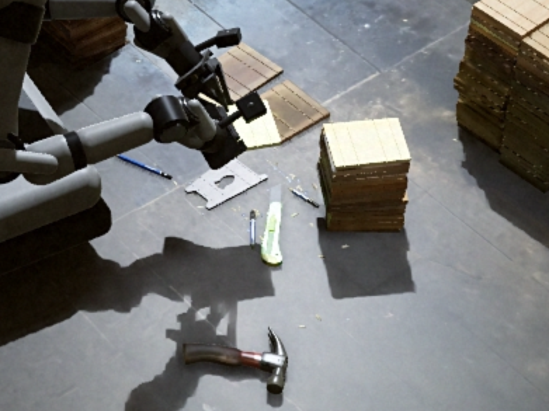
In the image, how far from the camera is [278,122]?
355.6cm

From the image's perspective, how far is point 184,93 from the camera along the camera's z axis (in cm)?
321.9

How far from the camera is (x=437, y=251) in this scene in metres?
3.338

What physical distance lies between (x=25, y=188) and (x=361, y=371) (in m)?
0.664

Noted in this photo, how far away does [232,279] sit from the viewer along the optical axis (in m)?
3.277

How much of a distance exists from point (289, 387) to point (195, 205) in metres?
0.469

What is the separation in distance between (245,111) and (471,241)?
544 mm

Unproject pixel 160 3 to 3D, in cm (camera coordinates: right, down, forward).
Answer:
(-24.0, -42.6, 382.1)

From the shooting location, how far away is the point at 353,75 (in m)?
3.676

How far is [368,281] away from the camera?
3.283 metres

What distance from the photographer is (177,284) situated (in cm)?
326.7

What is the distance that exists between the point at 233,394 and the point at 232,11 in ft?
3.355

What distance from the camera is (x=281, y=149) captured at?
3.519 metres

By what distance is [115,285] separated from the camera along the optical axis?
10.697 ft

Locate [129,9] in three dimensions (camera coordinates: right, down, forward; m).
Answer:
(-0.252, -0.342, 3.159)

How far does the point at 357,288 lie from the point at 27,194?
0.617m

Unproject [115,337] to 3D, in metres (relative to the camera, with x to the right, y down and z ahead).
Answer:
(-0.279, 0.232, 3.175)

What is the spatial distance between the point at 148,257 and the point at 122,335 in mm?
193
